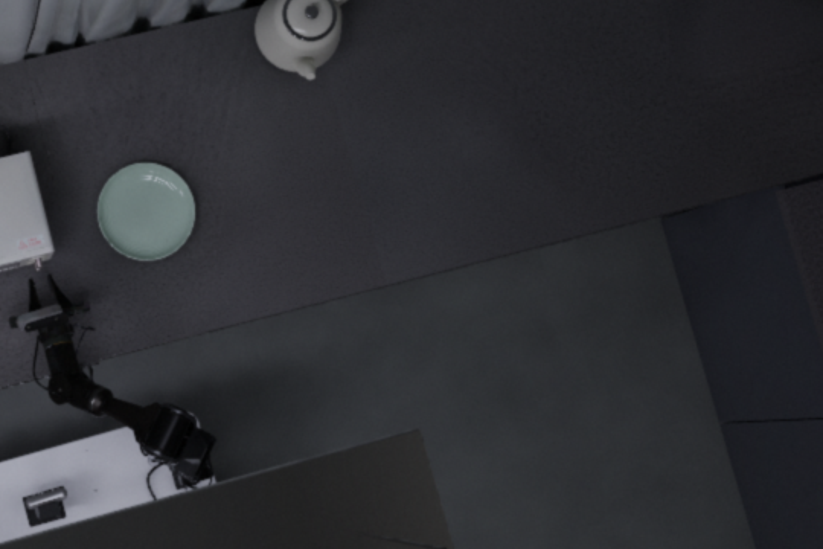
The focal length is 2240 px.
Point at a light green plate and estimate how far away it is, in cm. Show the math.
Location: (136, 192)
Endpoints: (97, 211), (195, 211)
Size in the image = 195 − 97 = 98 px
Real size ≈ 19.3 cm
Distance from the camera = focal length × real size ÷ size in the image = 2240 × 19.3 ÷ 98 = 441.1 cm
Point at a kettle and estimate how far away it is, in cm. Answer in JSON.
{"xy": [294, 11], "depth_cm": 434.1}
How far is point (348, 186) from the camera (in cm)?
449.4
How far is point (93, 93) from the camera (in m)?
4.488
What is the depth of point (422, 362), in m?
5.299
